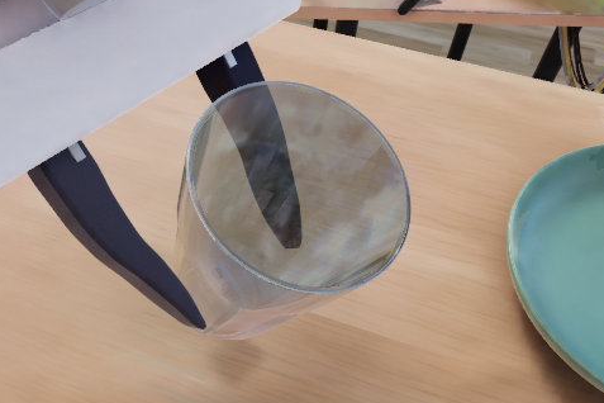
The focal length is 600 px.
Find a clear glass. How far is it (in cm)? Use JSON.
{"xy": [283, 242], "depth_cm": 30.1}
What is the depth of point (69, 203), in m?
0.232
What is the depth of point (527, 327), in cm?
33.8
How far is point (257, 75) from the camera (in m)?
0.277
